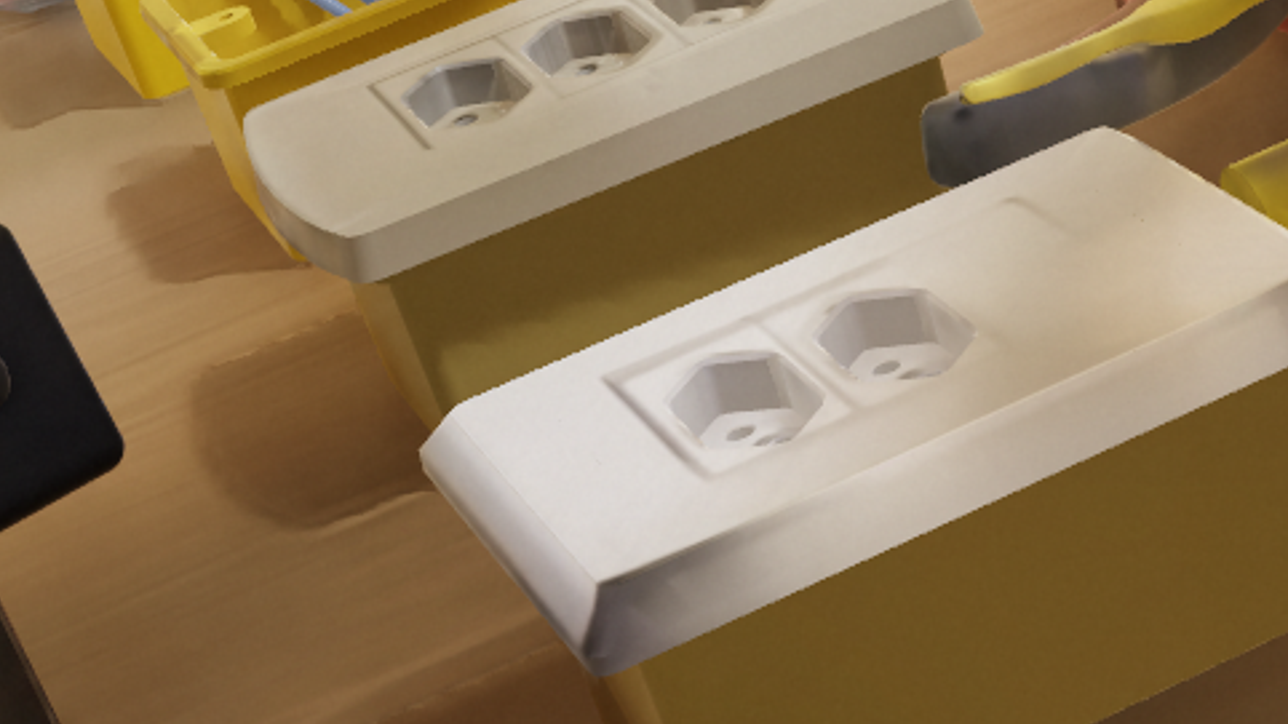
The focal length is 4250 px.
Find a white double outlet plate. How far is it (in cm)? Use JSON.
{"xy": [720, 452], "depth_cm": 56.3}
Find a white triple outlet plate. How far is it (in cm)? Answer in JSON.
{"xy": [338, 180], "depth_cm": 70.0}
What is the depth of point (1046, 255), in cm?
59.2
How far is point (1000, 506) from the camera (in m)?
0.56
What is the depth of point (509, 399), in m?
0.60
